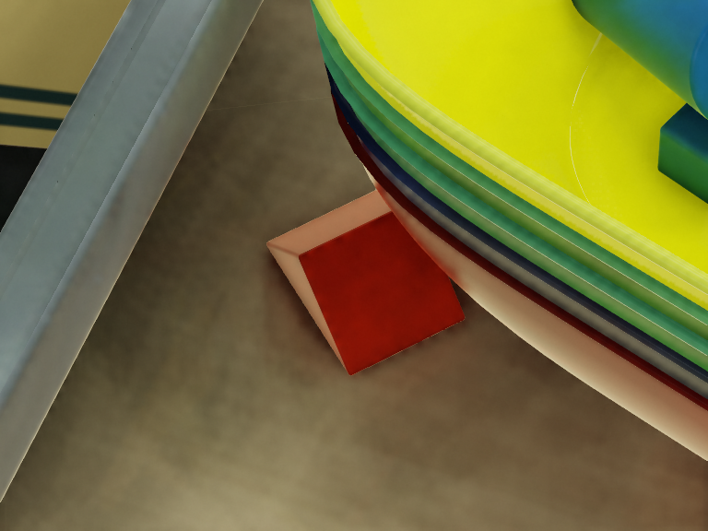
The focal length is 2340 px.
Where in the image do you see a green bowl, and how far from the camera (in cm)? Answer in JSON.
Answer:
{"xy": [430, 147], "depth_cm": 40.7}

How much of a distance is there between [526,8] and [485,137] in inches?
1.39

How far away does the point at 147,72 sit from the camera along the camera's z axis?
1.373 feet

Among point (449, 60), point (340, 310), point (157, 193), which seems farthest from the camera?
point (340, 310)

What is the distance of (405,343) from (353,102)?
0.100 m

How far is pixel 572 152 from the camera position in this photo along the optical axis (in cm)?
48.1

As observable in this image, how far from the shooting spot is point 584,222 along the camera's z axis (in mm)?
389

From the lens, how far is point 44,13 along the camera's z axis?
1.487 feet

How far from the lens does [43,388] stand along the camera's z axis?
0.399 m

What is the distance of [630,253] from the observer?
386mm

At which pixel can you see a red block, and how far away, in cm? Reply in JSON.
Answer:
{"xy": [341, 251], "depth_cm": 50.7}

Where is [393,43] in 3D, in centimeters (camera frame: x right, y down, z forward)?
(0.8, -4.3, 45.2)

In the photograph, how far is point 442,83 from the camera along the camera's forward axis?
0.462 meters

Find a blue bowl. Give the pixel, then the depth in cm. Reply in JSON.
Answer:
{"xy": [513, 260], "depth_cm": 41.7}

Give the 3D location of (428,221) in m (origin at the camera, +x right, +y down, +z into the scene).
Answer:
(0.014, -0.008, 0.434)

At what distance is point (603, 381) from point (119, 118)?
10.3cm

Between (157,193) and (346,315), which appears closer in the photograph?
(157,193)

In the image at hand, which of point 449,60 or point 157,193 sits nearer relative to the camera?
point 157,193

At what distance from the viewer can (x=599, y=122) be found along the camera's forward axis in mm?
485
